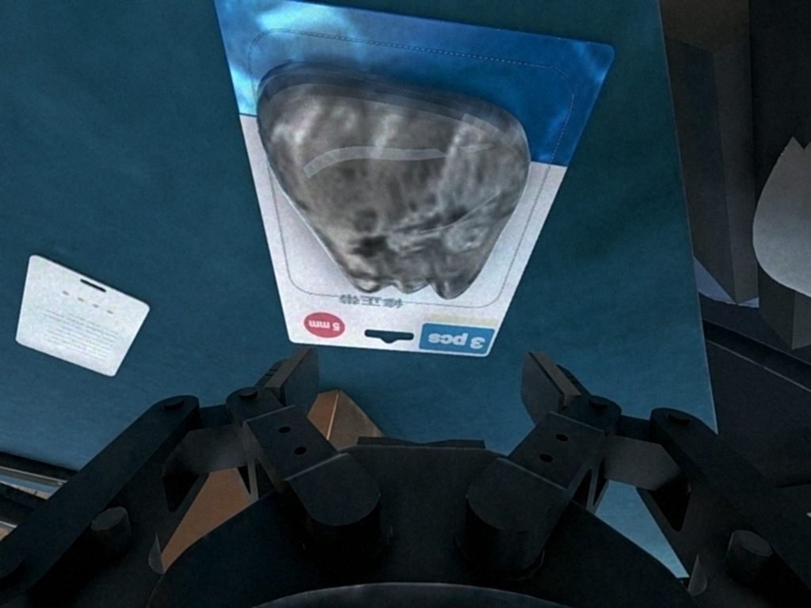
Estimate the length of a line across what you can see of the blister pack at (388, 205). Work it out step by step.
Physical size ~ 16.2 cm
Endpoints: (368, 348), (415, 16)
Size in the image = sqrt((415 - 368)**2 + (348 - 16)**2) = 335 px
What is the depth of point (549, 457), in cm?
7.3
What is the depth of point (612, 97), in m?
0.13
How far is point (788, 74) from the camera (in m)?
0.11
